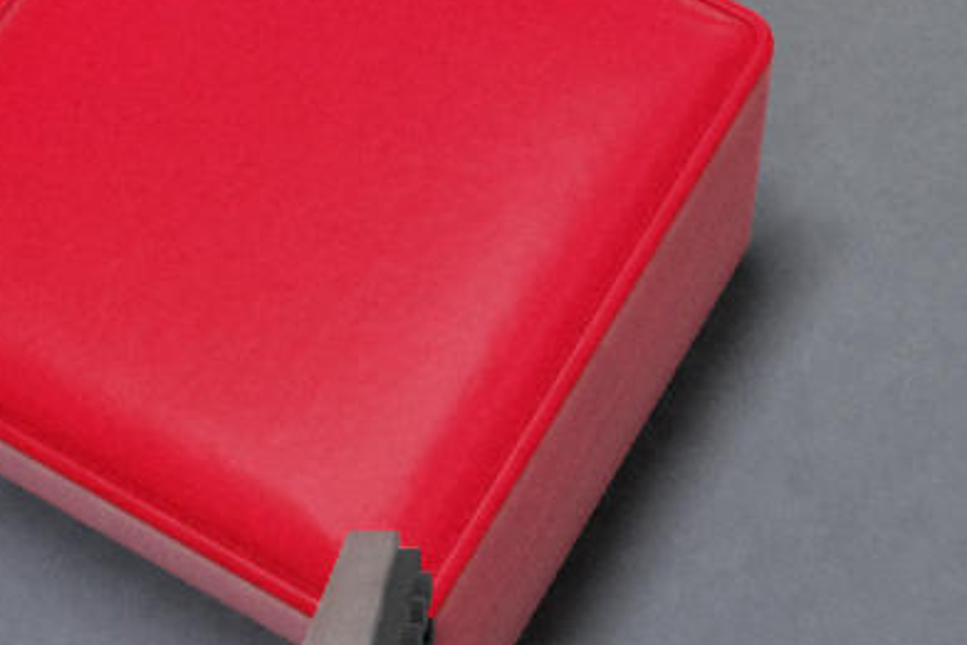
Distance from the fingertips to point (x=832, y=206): 164 mm.
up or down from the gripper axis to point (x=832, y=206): Down.
